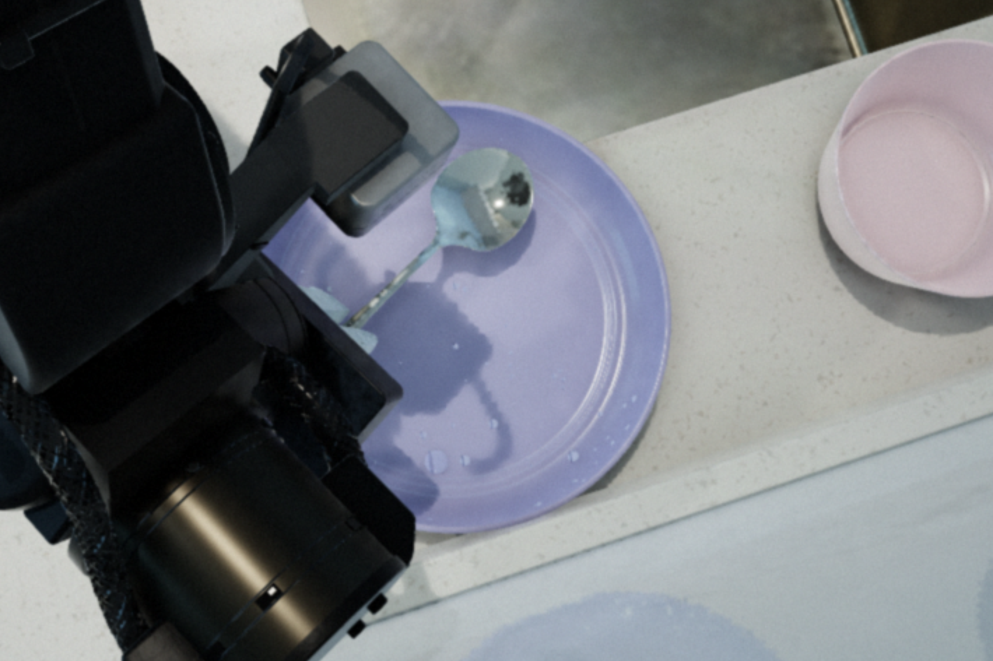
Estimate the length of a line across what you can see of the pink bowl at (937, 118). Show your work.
Physical span ~ 11.5 cm
Opposite edges: (943, 39), (943, 294)
Span in the image = 294 - 39 = 255 px
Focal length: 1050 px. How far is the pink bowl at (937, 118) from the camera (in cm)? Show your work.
Depth = focal length * physical span / span in the image = 1050 * 11.5 / 255 = 47.4 cm
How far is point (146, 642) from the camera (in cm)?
23.8
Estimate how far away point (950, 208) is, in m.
0.513
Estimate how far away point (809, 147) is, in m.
0.518
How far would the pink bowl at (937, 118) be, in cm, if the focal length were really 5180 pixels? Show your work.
Depth = focal length * physical span / span in the image = 5180 * 11.5 / 255 = 233.6 cm
